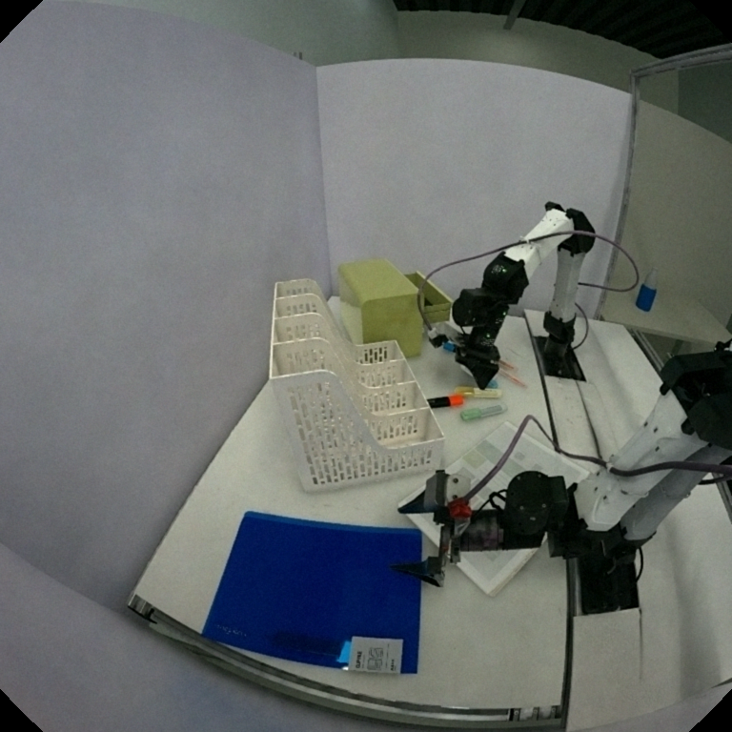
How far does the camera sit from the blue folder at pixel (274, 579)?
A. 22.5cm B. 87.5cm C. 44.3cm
C.
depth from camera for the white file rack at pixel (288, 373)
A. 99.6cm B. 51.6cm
B.
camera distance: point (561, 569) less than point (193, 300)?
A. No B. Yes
B.
